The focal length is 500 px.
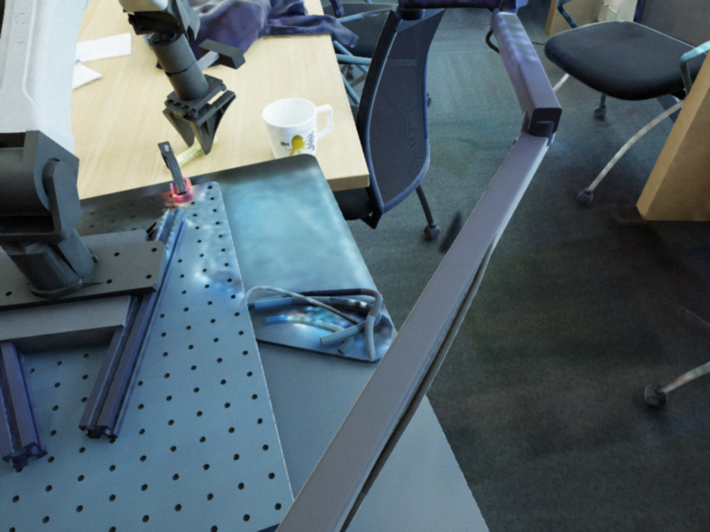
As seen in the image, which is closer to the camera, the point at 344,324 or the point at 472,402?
the point at 344,324

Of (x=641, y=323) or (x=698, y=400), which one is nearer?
(x=698, y=400)

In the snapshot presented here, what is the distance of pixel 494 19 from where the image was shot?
48.6 centimetres

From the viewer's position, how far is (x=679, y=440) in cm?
128.4

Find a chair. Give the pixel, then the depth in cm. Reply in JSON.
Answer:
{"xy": [650, 46], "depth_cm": 178.1}

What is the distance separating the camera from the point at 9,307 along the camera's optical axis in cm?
50.6

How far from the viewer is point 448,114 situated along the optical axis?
2.404 metres

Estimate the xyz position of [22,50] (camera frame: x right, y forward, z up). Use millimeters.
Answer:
(-306, 464, 199)

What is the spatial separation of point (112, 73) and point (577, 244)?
1529 mm

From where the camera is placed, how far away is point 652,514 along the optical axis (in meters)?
1.167

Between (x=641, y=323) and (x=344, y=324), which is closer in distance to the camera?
(x=344, y=324)

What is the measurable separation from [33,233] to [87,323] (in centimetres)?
9.8

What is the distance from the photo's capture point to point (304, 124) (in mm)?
849

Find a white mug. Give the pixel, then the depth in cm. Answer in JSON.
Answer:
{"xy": [288, 129], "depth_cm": 84.7}

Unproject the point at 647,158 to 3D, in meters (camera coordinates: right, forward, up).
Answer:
(1.223, 2.101, 0.447)

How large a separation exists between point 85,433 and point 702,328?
1667 millimetres

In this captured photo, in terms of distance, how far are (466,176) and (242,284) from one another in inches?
65.46

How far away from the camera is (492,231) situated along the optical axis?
30.1cm

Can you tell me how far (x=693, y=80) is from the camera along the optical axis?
5.421 feet
